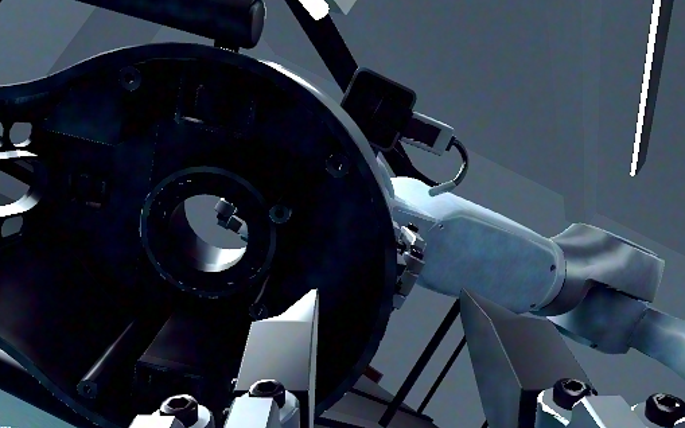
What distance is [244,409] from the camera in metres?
0.097

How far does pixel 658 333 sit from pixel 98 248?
59.6 centimetres

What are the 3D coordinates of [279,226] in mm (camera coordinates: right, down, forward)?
(-20, 4, 229)

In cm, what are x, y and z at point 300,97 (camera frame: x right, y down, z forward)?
(-1.1, -3.0, 18.5)

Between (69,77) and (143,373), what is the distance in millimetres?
93

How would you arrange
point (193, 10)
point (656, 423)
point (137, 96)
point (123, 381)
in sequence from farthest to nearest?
point (123, 381) → point (137, 96) → point (193, 10) → point (656, 423)

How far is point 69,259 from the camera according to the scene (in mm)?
250

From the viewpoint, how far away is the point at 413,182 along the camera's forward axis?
599 millimetres

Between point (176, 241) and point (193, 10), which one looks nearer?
point (193, 10)

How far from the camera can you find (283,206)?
0.210 m

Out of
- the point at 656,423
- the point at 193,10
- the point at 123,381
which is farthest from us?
the point at 123,381

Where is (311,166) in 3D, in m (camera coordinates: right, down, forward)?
(-0.010, -0.016, 0.238)

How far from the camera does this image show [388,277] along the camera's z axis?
0.198 m

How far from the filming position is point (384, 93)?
45.2 cm

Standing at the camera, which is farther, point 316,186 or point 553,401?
point 316,186

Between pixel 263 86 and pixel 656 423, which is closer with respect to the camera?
pixel 656 423

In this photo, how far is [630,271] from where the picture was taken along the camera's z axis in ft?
2.264

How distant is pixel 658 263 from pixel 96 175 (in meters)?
0.616

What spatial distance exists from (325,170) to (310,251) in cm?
2.9

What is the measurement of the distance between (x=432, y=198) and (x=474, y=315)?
410 millimetres

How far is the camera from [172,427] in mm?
94

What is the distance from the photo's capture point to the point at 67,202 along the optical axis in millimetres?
248

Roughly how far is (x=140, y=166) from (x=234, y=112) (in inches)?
2.36
